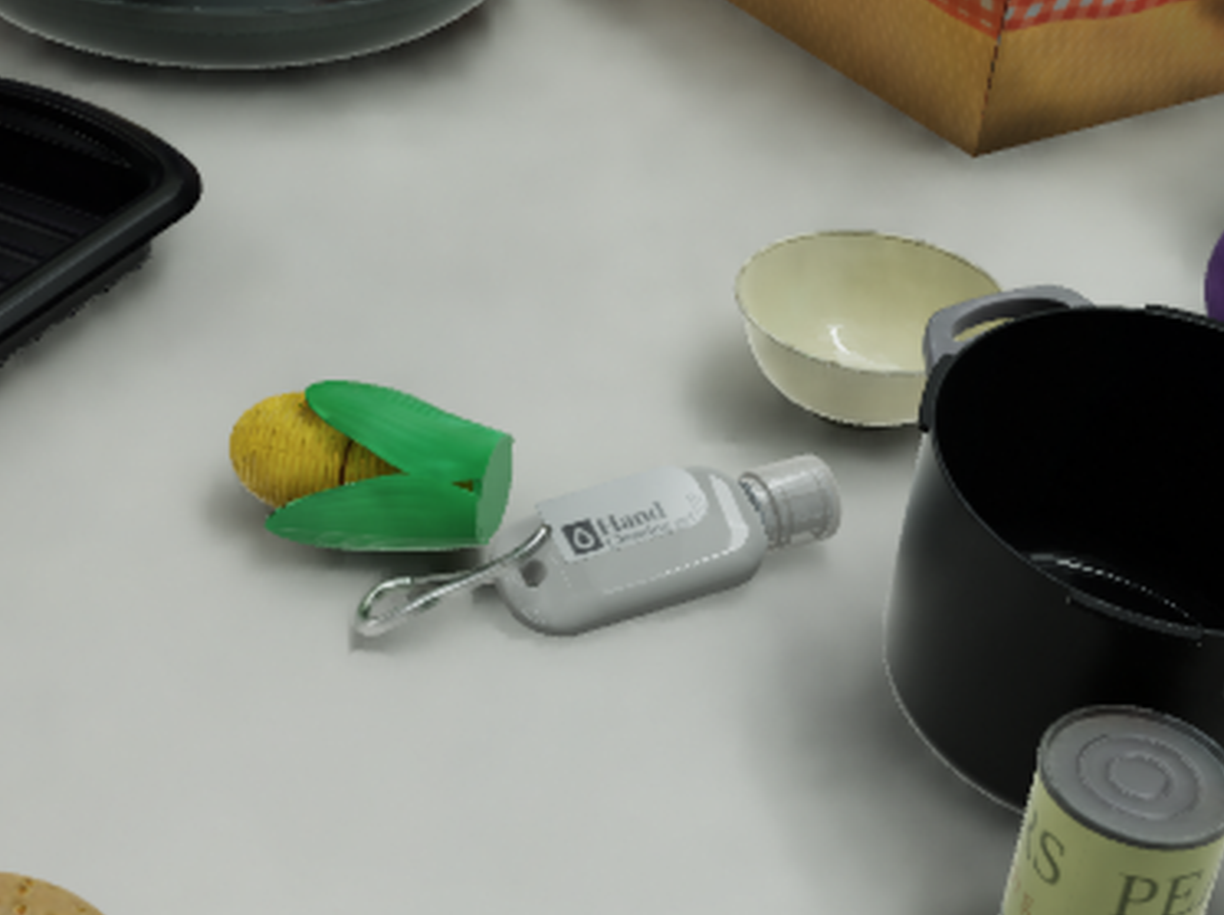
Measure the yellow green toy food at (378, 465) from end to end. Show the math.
Real size ≈ 7.6 cm
Opposite edges: (232, 465), (511, 465)
Apparent size = 511 - 232 = 279 px
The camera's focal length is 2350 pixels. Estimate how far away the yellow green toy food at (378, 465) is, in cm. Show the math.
Depth = focal length · real size / apparent size = 2350 · 7.6 / 279 = 64.0 cm
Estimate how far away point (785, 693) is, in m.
0.606
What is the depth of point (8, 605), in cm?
61.8
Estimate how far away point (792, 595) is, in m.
0.639
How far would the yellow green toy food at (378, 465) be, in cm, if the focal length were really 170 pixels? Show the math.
Depth = focal length · real size / apparent size = 170 · 7.6 / 279 = 4.6 cm
